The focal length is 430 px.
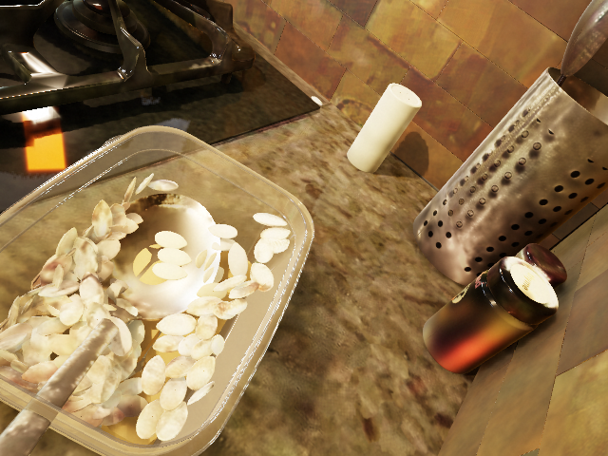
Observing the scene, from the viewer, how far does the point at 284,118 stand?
0.464m

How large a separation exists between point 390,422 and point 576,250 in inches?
9.20

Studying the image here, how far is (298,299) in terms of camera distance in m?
0.316

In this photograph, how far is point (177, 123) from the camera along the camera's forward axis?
1.262 ft

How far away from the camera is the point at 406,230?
0.430 m

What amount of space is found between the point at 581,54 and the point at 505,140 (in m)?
0.080

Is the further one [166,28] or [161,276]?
[166,28]

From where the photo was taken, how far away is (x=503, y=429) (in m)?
0.233

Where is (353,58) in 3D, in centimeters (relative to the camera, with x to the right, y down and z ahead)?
(5.8, -19.8, 50.4)

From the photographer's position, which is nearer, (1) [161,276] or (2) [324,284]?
(1) [161,276]

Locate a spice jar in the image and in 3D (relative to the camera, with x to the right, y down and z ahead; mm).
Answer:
(459,321), at (111, 67, 308)

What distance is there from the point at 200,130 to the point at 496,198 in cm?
26.1

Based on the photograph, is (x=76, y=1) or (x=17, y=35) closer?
(x=17, y=35)

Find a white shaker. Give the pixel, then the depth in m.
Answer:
(395, 119), 0.421 m

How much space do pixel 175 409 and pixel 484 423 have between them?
7.13 inches

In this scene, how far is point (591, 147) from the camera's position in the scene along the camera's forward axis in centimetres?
30.1

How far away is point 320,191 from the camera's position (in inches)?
16.27

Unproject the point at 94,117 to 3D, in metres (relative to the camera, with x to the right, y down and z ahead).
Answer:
(-0.168, -0.089, 0.347)

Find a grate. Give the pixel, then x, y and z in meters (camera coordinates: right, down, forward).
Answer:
[17,54], at (-0.210, -0.127, 0.316)

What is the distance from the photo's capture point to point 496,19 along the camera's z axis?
409 mm
